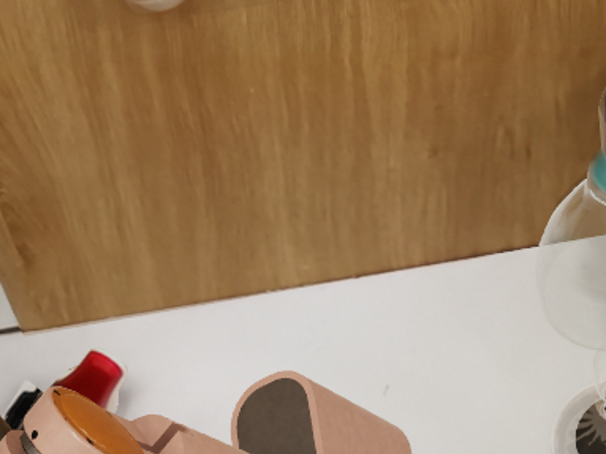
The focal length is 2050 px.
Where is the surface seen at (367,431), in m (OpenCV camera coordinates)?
(0.030, 0.095, 0.946)

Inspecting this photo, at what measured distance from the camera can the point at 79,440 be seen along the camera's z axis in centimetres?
77.8

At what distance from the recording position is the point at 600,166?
43.18 inches

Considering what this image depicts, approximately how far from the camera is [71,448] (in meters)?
0.779

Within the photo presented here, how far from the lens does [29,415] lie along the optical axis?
796 mm

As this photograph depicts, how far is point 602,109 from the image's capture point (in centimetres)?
107.6

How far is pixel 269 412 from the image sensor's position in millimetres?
930

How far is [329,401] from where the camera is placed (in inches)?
36.53

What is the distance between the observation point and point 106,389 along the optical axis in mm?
1166

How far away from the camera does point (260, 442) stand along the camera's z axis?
3.040ft
